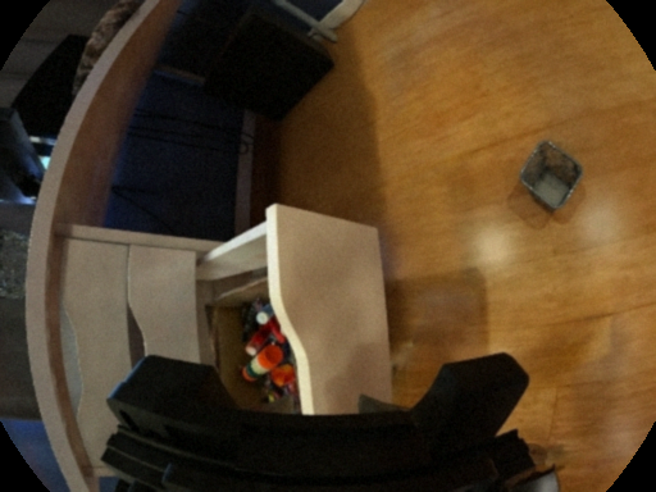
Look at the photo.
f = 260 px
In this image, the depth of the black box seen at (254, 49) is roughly 74.6cm.
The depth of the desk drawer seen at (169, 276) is 31.2cm.
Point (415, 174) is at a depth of 62.6cm.
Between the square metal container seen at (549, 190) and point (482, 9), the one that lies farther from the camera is point (482, 9).
